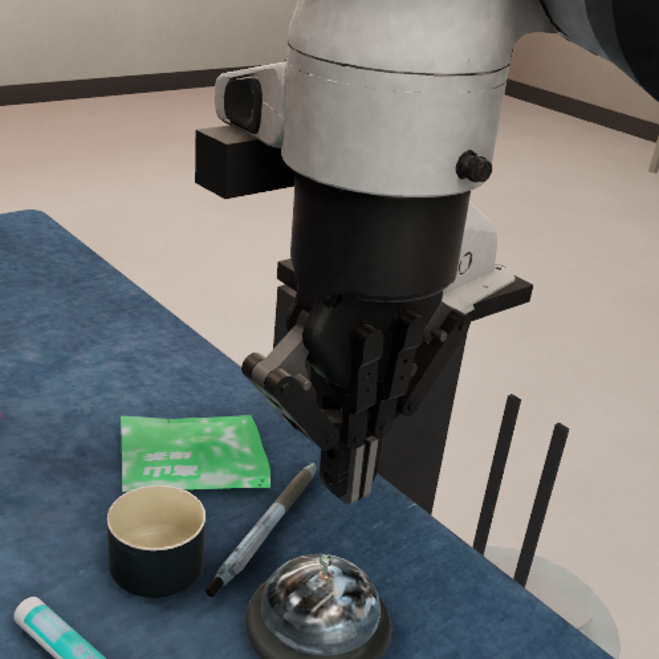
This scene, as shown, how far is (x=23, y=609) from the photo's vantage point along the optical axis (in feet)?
1.54

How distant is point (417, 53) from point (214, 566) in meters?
0.34

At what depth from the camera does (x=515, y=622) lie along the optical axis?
0.52 meters

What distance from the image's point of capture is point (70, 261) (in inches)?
35.40

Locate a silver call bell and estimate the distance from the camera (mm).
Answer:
(309, 638), 462 mm

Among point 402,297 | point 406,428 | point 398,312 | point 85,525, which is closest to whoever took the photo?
point 402,297

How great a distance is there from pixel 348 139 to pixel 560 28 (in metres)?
0.09

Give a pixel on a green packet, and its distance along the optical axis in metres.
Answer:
(143, 462), 0.613 metres

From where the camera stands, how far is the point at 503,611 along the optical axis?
20.75 inches

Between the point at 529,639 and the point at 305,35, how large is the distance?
1.192ft

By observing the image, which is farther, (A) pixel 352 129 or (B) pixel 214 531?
(B) pixel 214 531

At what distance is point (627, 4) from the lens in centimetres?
25.4

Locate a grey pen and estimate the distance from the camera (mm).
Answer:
(288, 499), 585 mm

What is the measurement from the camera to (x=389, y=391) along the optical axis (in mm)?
417

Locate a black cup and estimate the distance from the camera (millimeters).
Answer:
[157, 520], 547 millimeters

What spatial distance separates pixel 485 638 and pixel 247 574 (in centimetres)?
14.6

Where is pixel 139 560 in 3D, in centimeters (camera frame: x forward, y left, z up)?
(49.0, 10.7, -13.0)

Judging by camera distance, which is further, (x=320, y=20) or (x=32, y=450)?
(x=32, y=450)

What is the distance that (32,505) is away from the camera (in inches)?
22.38

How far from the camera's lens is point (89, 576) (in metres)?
0.52

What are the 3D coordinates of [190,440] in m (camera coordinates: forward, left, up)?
(0.635, 0.101, -0.081)
